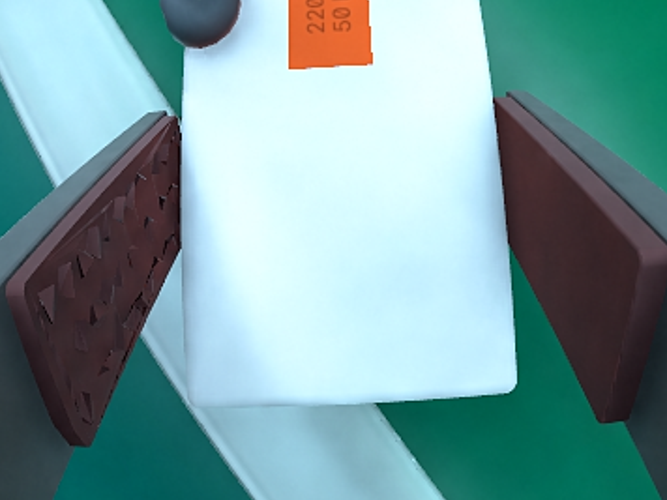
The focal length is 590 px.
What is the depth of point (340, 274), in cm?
8.6
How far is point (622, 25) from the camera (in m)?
0.17
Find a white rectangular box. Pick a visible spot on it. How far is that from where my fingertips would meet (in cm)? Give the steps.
Where the fingertips would meet: pixel (339, 157), depth ≈ 9.5 cm
White rectangular box: pixel (401, 169), depth ≈ 8.7 cm
Forward = object depth - fingertip depth = 8.7 - 9.5 = -0.8 cm
Right of the fingertips ≈ 1.0 cm
Down from the fingertips ≈ 0.3 cm
Distance = sqrt(forward^2 + right^2 + down^2) = sqrt((-0.8)^2 + 1.0^2 + 0.3^2) = 1.3 cm
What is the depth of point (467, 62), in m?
0.09
